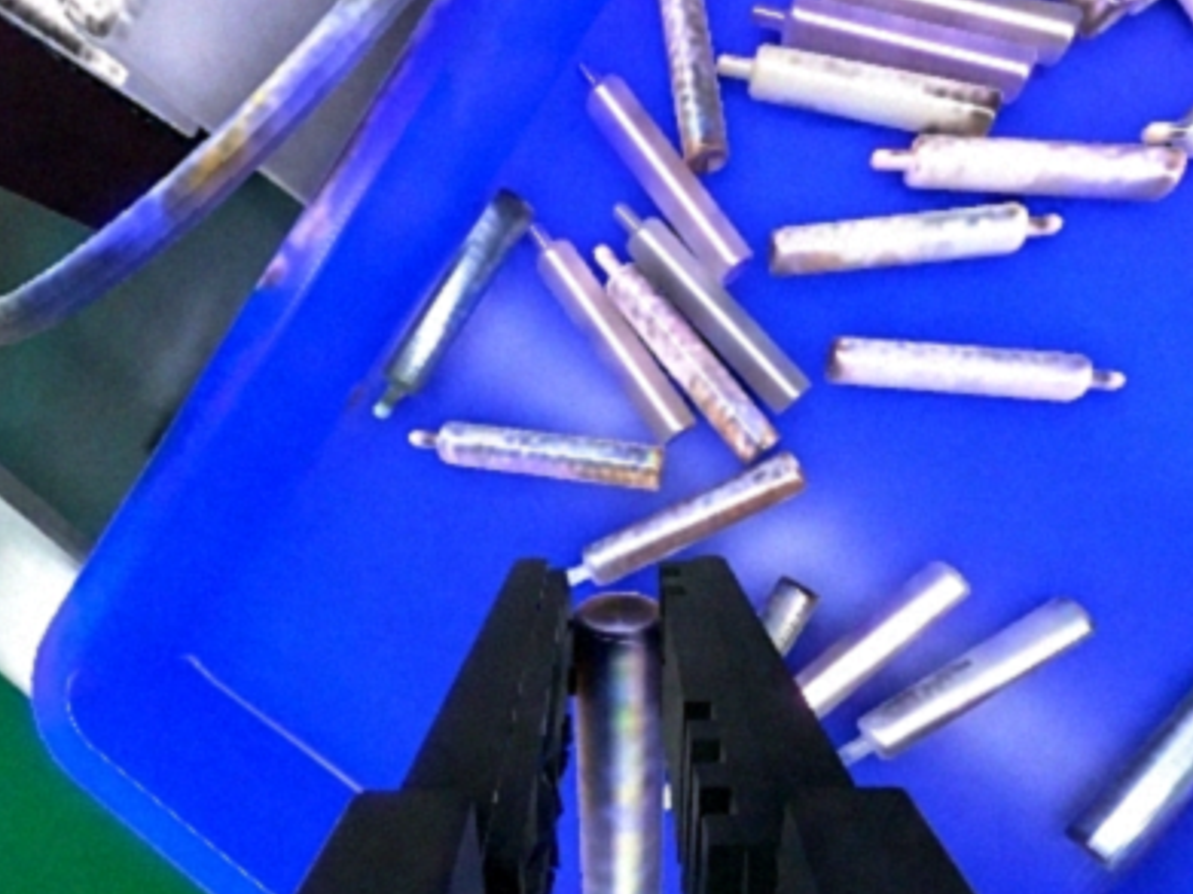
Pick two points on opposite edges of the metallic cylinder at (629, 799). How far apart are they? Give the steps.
Physical size: about 1.0 cm
Endpoints: (580, 801), (664, 799)
Size in the image = sqrt((664 - 580)^2 + (801 - 799)^2) = 84 px
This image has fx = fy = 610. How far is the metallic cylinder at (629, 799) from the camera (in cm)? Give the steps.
Distance from the camera = focal length * physical size / size in the image = 610 * 1.0 / 84 = 7.3 cm
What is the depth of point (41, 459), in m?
0.19
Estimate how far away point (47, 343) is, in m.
0.19
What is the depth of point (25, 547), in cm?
17.8
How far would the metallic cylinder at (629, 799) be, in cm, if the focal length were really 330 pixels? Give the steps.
Distance from the camera = focal length * physical size / size in the image = 330 * 1.0 / 84 = 3.9 cm
